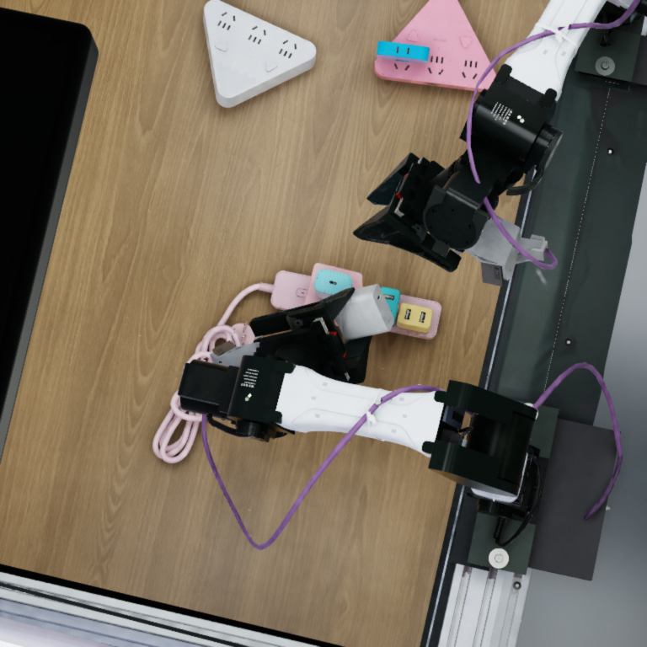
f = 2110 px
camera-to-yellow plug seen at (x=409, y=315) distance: 251 centimeters.
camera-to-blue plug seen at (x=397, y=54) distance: 253 centimeters.
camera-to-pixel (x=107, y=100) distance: 262 centimeters.
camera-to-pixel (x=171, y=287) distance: 258 centimeters.
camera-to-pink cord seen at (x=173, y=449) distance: 254 centimeters.
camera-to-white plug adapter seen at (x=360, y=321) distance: 238 centimeters.
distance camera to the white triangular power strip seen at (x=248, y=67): 258 centimeters.
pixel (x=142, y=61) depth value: 262 centimeters.
